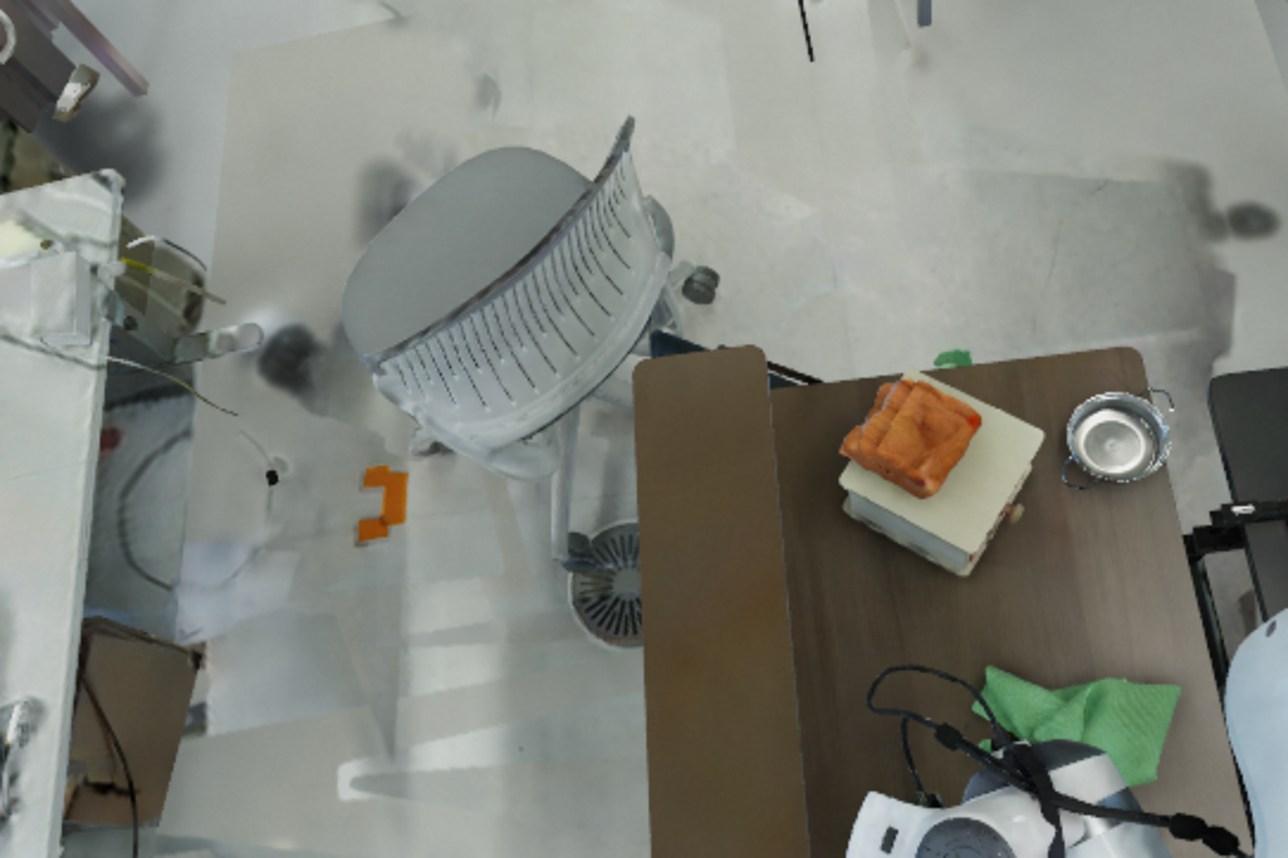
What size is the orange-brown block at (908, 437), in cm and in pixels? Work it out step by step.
Actual size: about 10.5 cm
Edge pixels: (885, 479), (938, 387)
Size in pixels = sqrt((938 - 885)^2 + (479 - 387)^2) = 106 px
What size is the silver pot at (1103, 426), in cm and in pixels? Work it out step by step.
Actual size: about 10.2 cm
Edge pixels: (1110, 392), (1123, 484)
Size in pixels = sqrt((1123 - 1110)^2 + (484 - 392)^2) = 93 px
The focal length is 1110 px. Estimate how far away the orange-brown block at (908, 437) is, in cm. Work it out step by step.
Depth = focal length * actual size / size in pixels = 1110 * 10.5 / 106 = 110.0 cm
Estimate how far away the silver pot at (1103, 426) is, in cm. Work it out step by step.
Depth = focal length * actual size / size in pixels = 1110 * 10.2 / 93 = 121.7 cm
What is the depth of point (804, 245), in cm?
216.2
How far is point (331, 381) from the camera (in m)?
2.31
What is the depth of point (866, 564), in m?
1.21
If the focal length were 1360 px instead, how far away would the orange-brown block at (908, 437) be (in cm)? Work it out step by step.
Depth = focal length * actual size / size in pixels = 1360 * 10.5 / 106 = 134.7 cm
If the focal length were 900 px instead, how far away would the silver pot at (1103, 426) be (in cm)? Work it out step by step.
Depth = focal length * actual size / size in pixels = 900 * 10.2 / 93 = 98.7 cm
